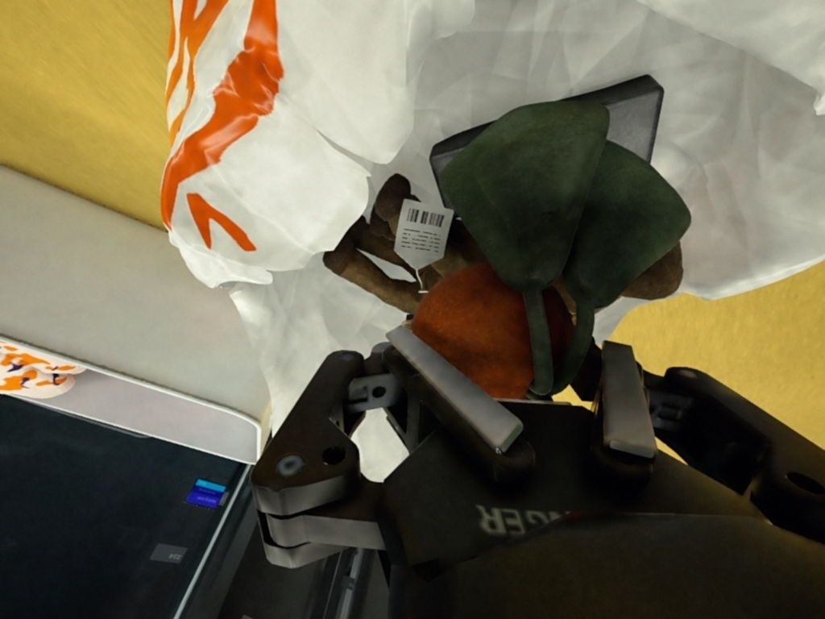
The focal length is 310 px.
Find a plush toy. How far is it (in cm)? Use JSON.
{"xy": [536, 199], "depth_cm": 12.1}
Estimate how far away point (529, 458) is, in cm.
6.7
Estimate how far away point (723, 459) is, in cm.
9.3
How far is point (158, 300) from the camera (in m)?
0.306
